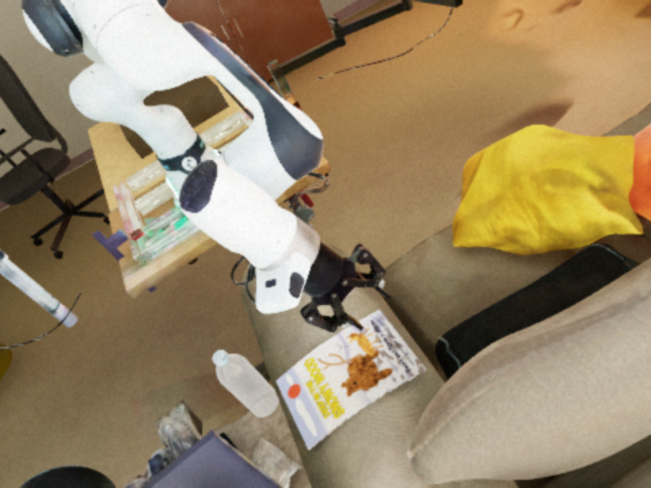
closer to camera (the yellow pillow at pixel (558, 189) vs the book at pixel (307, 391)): The book
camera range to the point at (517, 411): 0.521 metres
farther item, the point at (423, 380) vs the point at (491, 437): The point at (423, 380)
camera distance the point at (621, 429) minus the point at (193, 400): -1.388 metres
